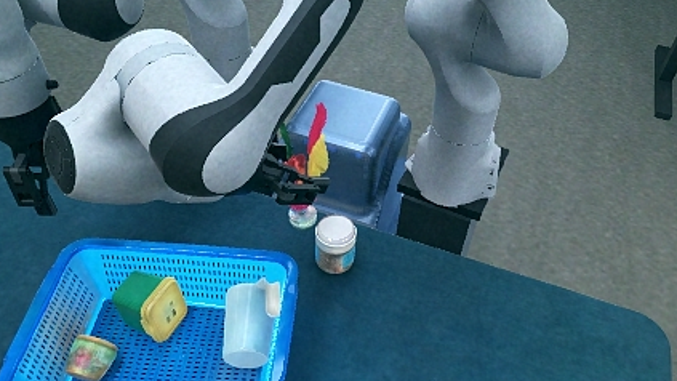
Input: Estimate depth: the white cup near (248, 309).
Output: 0.872 m.
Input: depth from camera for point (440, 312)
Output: 0.967 m.
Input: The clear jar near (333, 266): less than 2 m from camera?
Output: Yes.
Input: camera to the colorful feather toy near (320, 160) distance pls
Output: 0.777 m.
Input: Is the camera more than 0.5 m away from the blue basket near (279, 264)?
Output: Yes.
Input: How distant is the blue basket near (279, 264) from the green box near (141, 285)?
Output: 0.199 m.
